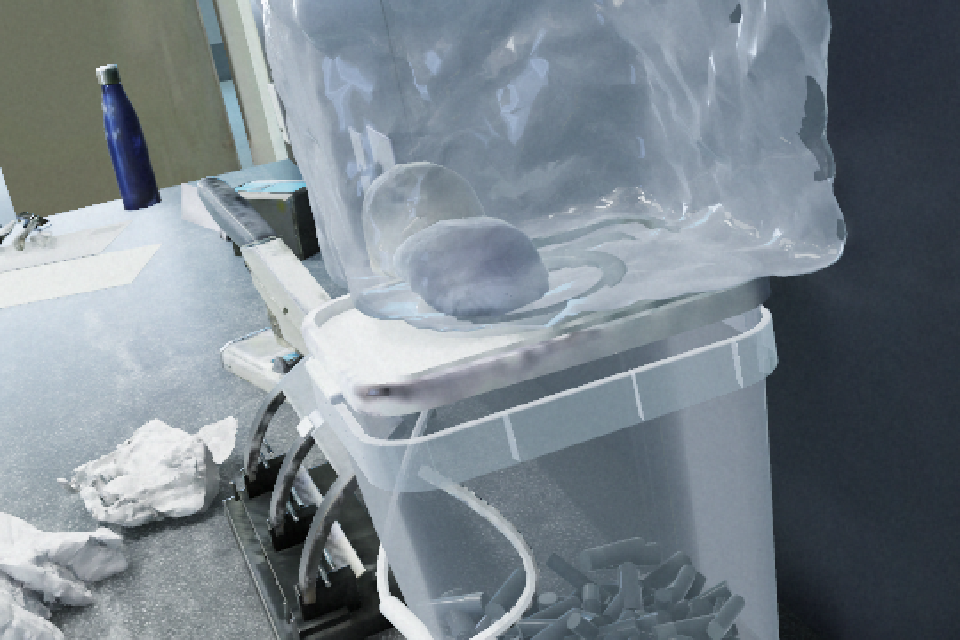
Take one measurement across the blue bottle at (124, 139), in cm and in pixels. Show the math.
Actual span ≈ 26.5 cm
Opposite edges: (105, 66), (143, 207)
Apparent span = √((143 − 105)² + (207 − 66)²) = 146 px
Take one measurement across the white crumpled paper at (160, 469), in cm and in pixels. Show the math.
Actual span ≈ 14.8 cm
Opposite edges: (64, 490), (230, 454)
Apparent span = √((230 − 64)² + (490 − 454)²) = 170 px
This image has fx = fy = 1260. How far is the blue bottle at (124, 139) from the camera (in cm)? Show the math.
Distance = focal length × actual span ÷ apparent span = 1260 × 26.5 ÷ 146 = 228.7 cm
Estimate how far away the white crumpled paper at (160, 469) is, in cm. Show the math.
Distance = focal length × actual span ÷ apparent span = 1260 × 14.8 ÷ 170 = 109.7 cm
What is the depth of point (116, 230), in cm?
221.3
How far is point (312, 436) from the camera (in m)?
0.940
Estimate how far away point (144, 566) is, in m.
1.016
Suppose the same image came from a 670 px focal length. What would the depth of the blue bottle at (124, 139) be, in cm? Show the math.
Distance = focal length × actual span ÷ apparent span = 670 × 26.5 ÷ 146 = 121.6 cm
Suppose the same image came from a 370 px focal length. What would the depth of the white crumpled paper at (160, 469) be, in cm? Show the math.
Distance = focal length × actual span ÷ apparent span = 370 × 14.8 ÷ 170 = 32.2 cm
